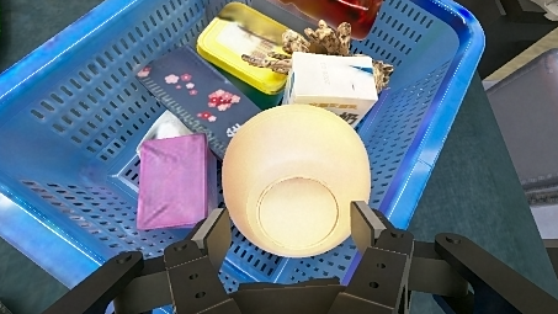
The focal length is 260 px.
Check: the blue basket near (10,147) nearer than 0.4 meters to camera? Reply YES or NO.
YES.

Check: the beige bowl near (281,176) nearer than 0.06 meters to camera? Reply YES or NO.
NO.

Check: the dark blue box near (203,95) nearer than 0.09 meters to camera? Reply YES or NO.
NO.

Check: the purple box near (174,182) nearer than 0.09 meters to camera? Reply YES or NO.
NO.

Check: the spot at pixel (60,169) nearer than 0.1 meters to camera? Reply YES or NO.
NO.

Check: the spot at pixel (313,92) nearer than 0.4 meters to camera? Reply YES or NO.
YES.

